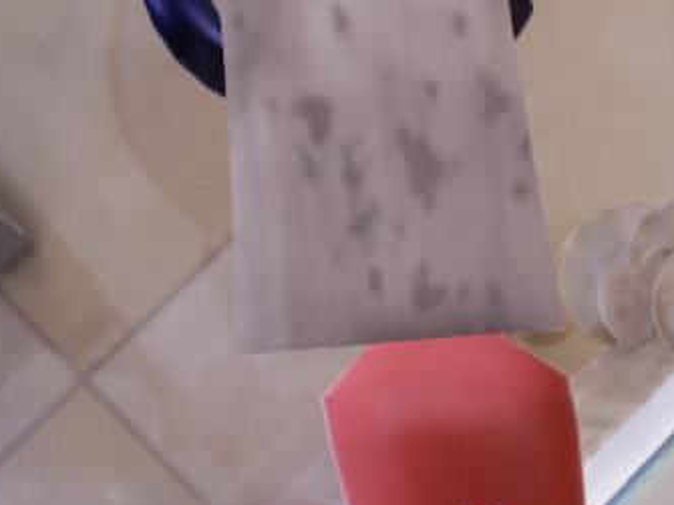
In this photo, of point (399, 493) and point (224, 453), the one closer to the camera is point (399, 493).
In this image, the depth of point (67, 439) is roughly 68.3 cm.
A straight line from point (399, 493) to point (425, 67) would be 3.9 cm long.
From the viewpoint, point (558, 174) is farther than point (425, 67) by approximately 61.8 cm.
